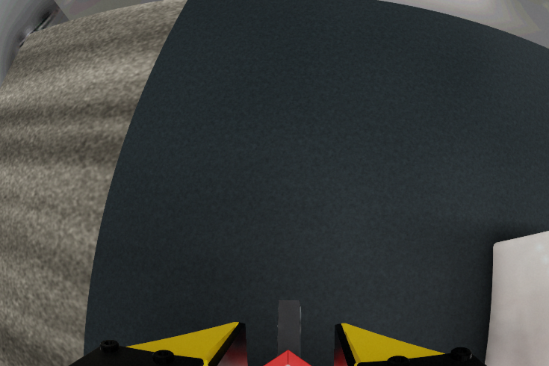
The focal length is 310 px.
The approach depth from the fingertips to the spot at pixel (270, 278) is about 18.8 cm.
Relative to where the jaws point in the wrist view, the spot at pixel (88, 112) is 17.3 cm up.
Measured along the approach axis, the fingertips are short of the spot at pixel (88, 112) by 23.2 cm.
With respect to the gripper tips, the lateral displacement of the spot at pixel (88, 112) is 27.9 cm left.
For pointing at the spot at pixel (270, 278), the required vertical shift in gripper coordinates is down.
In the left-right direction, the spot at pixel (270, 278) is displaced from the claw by 2.7 cm left.
